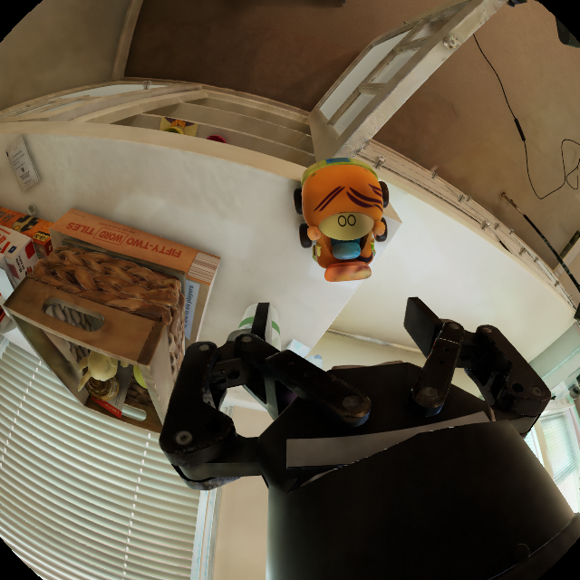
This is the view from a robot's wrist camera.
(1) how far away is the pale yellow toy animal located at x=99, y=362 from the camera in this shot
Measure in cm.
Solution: The camera is 29.6 centimeters from the pale yellow toy animal located at x=99, y=362.
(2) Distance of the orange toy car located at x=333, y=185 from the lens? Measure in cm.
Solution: Roughly 21.5 centimeters from the viewpoint.
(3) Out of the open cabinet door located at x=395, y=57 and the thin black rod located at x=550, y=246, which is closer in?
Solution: The nearer one is the open cabinet door.
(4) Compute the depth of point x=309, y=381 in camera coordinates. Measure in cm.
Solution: About 8.1 centimeters from the camera.
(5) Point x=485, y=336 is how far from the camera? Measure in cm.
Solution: The depth is 10.1 centimeters.
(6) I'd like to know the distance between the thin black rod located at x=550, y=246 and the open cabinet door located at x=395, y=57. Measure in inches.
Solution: Just about 48.4 inches.
